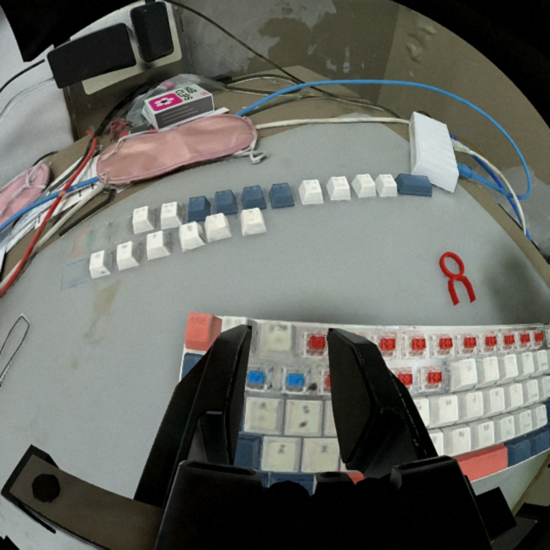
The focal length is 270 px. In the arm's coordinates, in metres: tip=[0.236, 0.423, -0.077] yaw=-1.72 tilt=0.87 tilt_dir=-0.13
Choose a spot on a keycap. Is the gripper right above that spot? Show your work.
Keycap: at (284, 334)
Going straight down, the gripper lands at: (289, 345)
Offset right in the image ≈ -0.003 m
Offset up in the image ≈ 0.005 m
Image right, in the arm's axes = (cos(yaw), sin(yaw)) = (cos(-1.72), sin(-1.72)) = (-0.149, -0.989)
Image up, in the arm's axes = (-sin(yaw), cos(yaw)) = (0.989, -0.149)
Move = offset right × image right + offset up × image up = -0.003 × (-0.149, -0.989) + 0.005 × (0.989, -0.149) = (0.005, 0.002) m
New position = tip + move = (0.236, 0.423) + (0.005, 0.002) = (0.241, 0.425) m
Distance to move = √(0.005² + 0.002²) = 0.005 m
Lined up (within 0.02 m)? 0.005 < 0.02, so yes
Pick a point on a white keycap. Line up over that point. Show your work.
White keycap: at (194, 234)
Going straight down, the gripper lands at: (289, 345)
Offset right in the image ≈ -0.069 m
Offset up in the image ≈ 0.079 m
Image right, in the arm's axes = (cos(yaw), sin(yaw)) = (cos(-1.72), sin(-1.72)) = (-0.149, -0.989)
Image up, in the arm's axes = (-sin(yaw), cos(yaw)) = (0.989, -0.149)
Move = offset right × image right + offset up × image up = -0.069 × (-0.149, -0.989) + 0.079 × (0.989, -0.149) = (0.088, 0.056) m
New position = tip + move = (0.236, 0.423) + (0.088, 0.056) = (0.324, 0.479) m
Distance to move = √(0.088² + 0.056²) = 0.104 m
Lined up to begin with (within 0.02 m)? 0.104 ≥ 0.02, so no
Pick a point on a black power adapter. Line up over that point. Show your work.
Black power adapter: at (141, 18)
Going straight down, the gripper lands at: (289, 345)
Offset right in the image ≈ -0.165 m
Offset up in the image ≈ 0.273 m
Image right, in the arm's axes = (cos(yaw), sin(yaw)) = (cos(-1.72), sin(-1.72)) = (-0.149, -0.989)
Image up, in the arm's axes = (-sin(yaw), cos(yaw)) = (0.989, -0.149)
Move = offset right × image right + offset up × image up = -0.165 × (-0.149, -0.989) + 0.273 × (0.989, -0.149) = (0.295, 0.123) m
New position = tip + move = (0.236, 0.423) + (0.295, 0.123) = (0.531, 0.546) m
Distance to move = √(0.295² + 0.123²) = 0.320 m
Lined up to begin with (within 0.02 m)? 0.320 ≥ 0.02, so no
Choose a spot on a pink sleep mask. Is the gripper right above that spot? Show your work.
Pink sleep mask: at (186, 151)
Going straight down, the gripper lands at: (289, 345)
Offset right in the image ≈ -0.102 m
Offset up in the image ≈ 0.175 m
Image right, in the arm's axes = (cos(yaw), sin(yaw)) = (cos(-1.72), sin(-1.72)) = (-0.149, -0.989)
Image up, in the arm's axes = (-sin(yaw), cos(yaw)) = (0.989, -0.149)
Move = offset right × image right + offset up × image up = -0.102 × (-0.149, -0.989) + 0.175 × (0.989, -0.149) = (0.188, 0.075) m
New position = tip + move = (0.236, 0.423) + (0.188, 0.075) = (0.424, 0.498) m
Distance to move = √(0.188² + 0.075²) = 0.202 m
Lined up (within 0.02 m)? 0.202 ≥ 0.02, so no
